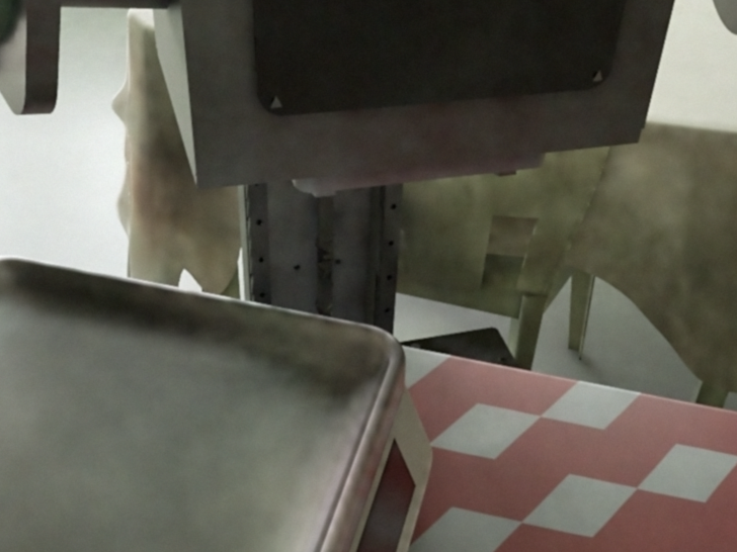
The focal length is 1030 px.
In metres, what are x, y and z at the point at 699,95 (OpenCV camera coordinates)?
(0.373, -0.205, 1.149)

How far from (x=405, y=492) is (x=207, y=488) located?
11.4cm

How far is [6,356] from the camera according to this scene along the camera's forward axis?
52.9 centimetres

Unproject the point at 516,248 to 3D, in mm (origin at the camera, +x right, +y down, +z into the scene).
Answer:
(185, -35, 1275)

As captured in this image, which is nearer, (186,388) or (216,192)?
(186,388)

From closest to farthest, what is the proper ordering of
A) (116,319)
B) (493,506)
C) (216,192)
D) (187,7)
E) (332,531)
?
1. (332,531)
2. (187,7)
3. (116,319)
4. (493,506)
5. (216,192)

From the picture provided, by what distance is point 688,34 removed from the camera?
1274mm

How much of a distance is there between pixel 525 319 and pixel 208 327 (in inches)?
32.01

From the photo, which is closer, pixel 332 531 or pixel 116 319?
pixel 332 531

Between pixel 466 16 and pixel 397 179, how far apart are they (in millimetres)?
108

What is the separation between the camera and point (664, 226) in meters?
1.19

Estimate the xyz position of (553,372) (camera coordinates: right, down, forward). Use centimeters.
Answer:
(32.2, 16.8, 176.5)

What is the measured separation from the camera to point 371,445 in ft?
1.54

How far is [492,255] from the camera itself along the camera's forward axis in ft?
4.45

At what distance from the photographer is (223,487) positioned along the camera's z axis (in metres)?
0.47

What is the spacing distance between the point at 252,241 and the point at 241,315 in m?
0.37

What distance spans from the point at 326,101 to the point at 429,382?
21.0 cm

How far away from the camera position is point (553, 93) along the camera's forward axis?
593 mm

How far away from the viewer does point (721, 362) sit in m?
1.29

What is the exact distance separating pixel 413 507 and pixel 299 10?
0.852ft

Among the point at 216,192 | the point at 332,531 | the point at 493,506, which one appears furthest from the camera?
the point at 216,192

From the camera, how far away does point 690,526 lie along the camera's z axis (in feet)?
1.91
